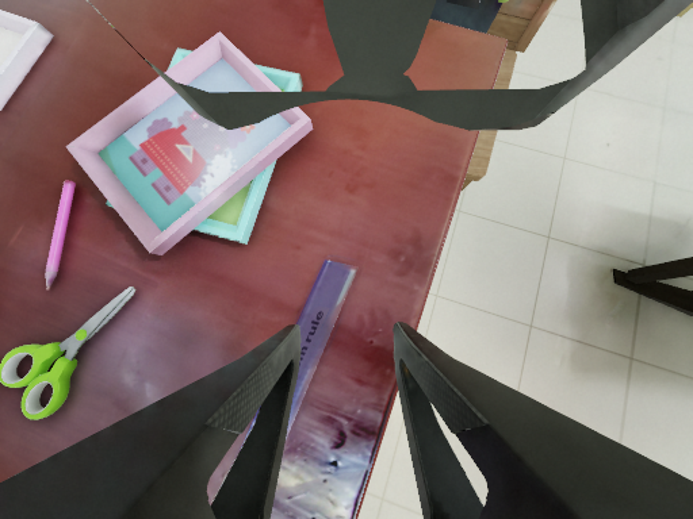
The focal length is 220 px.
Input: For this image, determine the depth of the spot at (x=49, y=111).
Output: 0.243 m.
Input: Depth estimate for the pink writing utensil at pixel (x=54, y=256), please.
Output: About 0.211 m from the camera.
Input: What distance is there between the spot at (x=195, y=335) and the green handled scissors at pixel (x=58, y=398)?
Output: Estimated: 0.119 m.
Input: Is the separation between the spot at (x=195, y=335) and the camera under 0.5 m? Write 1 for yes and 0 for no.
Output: 1
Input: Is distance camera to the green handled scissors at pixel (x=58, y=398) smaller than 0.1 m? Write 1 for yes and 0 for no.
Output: 0
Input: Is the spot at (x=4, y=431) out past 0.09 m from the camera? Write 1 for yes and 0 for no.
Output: 1
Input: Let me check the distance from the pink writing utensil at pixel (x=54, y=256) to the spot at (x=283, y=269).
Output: The distance is about 0.218 m.
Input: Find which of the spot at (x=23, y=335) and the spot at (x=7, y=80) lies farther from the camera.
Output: The spot at (x=7, y=80) lies farther out.
